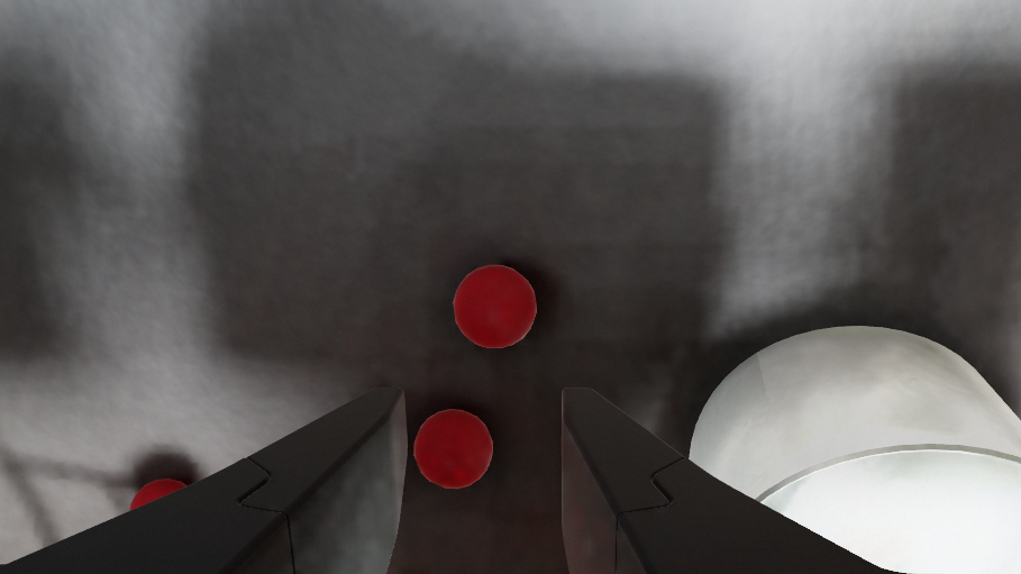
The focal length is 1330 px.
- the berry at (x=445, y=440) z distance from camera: 8.4 in.
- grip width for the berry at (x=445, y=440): 0.5 in.
